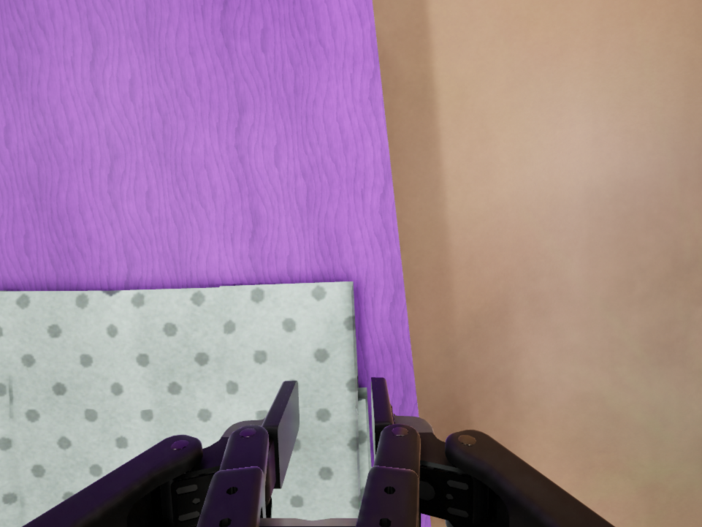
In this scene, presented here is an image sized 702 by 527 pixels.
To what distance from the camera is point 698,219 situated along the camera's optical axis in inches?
11.21

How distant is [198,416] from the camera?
0.725 ft

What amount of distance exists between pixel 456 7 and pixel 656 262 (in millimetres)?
247

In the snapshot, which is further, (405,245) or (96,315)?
(405,245)

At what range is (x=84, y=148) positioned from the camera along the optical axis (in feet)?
0.710

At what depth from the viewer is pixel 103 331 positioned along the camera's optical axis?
219 mm

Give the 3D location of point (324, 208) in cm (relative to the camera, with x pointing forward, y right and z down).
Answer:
(21.6, -1.6, -3.2)

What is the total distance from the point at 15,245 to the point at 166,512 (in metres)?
0.212

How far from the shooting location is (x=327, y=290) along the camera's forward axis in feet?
0.699

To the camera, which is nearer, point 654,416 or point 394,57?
point 394,57

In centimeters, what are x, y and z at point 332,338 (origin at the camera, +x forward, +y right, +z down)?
(21.3, -1.1, 4.3)

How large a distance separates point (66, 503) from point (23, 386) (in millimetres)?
194

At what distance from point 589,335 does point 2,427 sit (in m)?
0.412

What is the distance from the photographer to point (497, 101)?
0.918 feet

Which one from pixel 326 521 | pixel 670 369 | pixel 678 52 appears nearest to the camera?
pixel 326 521

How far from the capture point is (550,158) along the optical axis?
28.3 cm

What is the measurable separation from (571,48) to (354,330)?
262 millimetres

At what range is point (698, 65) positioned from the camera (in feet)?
0.897

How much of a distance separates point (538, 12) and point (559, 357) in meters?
0.263

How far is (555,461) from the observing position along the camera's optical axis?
0.308 meters

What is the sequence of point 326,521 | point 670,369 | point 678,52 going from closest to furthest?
point 326,521 → point 678,52 → point 670,369

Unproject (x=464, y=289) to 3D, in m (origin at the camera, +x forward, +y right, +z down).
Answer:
(0.295, 0.090, 0.021)

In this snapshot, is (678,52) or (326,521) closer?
(326,521)
